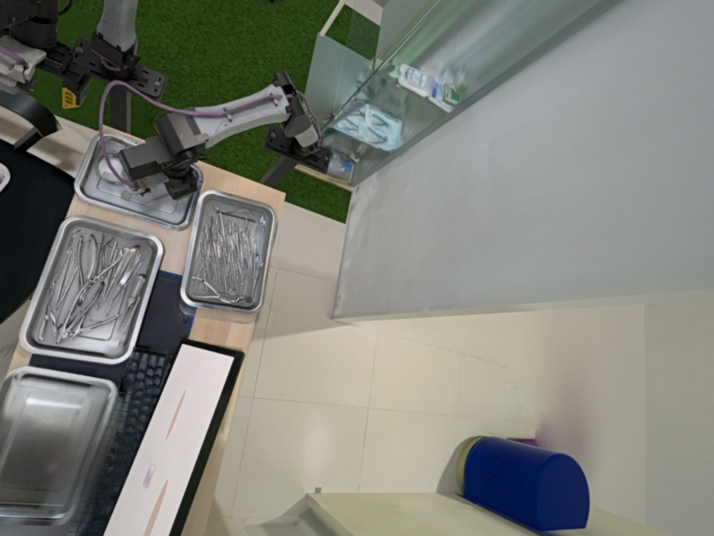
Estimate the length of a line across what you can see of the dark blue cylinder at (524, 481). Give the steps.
Actual size: about 35.9 cm
Opposite edges: (515, 519), (533, 446)
Size in the image = sqrt((533 - 515)^2 + (519 - 446)^2) = 75 px
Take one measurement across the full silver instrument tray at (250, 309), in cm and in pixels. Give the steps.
Actual size: about 32.0 cm
Opposite edges: (219, 310), (241, 196)
Size in the image = sqrt((241 - 219)^2 + (310 - 196)^2) = 116 px
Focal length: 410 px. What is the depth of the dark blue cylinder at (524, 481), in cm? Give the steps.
Depth = focal length * actual size / size in the image = 410 * 35.9 / 75 = 196.3 cm
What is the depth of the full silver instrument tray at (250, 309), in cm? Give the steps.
Depth = focal length * actual size / size in the image = 410 * 32.0 / 116 = 113.1 cm
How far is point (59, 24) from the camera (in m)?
1.656
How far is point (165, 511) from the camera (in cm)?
70.3
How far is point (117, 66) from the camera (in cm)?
93.2
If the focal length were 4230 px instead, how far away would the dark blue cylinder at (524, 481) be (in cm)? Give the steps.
Depth = focal length * actual size / size in the image = 4230 * 35.9 / 75 = 2024.8 cm
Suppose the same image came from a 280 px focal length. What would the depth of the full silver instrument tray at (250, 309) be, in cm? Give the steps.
Depth = focal length * actual size / size in the image = 280 * 32.0 / 116 = 77.2 cm
